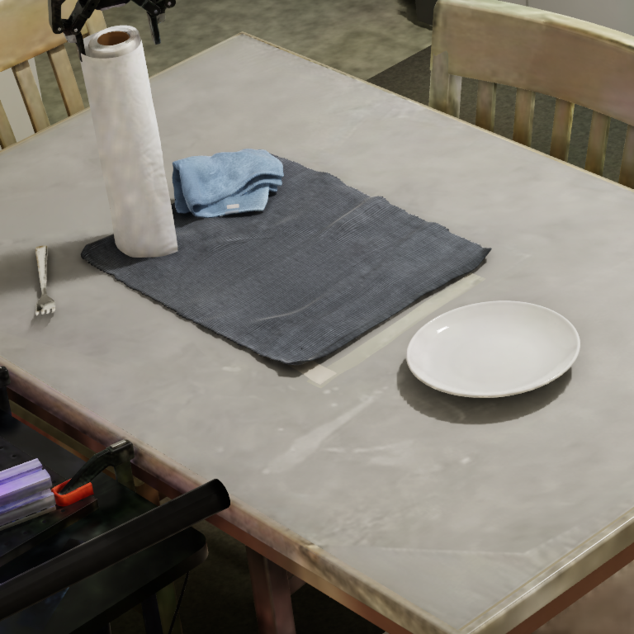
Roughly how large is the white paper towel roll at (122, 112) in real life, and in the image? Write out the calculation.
Real size: about 29.1 cm
Edges: (106, 28), (150, 257)
Size in pixels = sqrt((150 - 106)^2 + (257 - 28)^2) = 233 px
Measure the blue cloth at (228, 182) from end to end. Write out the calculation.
Real size: about 14.4 cm
Edges: (173, 191), (284, 175)
Size in pixels = sqrt((284 - 173)^2 + (191 - 175)^2) = 112 px
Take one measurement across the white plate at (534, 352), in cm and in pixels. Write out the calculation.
Real size: about 19.7 cm
Edges: (406, 355), (580, 343)
Size in pixels = sqrt((580 - 406)^2 + (355 - 343)^2) = 174 px
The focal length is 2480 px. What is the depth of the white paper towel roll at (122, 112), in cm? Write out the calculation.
Depth = focal length * real size / size in pixels = 2480 * 29.1 / 233 = 309.7 cm
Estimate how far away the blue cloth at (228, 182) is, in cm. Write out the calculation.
Depth = focal length * real size / size in pixels = 2480 * 14.4 / 112 = 318.9 cm
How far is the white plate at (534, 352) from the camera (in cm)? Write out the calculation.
Depth = focal length * real size / size in pixels = 2480 * 19.7 / 174 = 280.8 cm
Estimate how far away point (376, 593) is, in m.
2.504
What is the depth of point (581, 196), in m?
3.117
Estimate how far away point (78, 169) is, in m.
3.321
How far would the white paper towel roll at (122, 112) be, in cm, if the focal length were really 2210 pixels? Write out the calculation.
Depth = focal length * real size / size in pixels = 2210 * 29.1 / 233 = 276.0 cm
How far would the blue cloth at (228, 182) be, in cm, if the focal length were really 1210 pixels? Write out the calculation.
Depth = focal length * real size / size in pixels = 1210 * 14.4 / 112 = 155.6 cm
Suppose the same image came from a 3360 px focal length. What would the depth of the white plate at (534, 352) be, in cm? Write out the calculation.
Depth = focal length * real size / size in pixels = 3360 * 19.7 / 174 = 380.4 cm
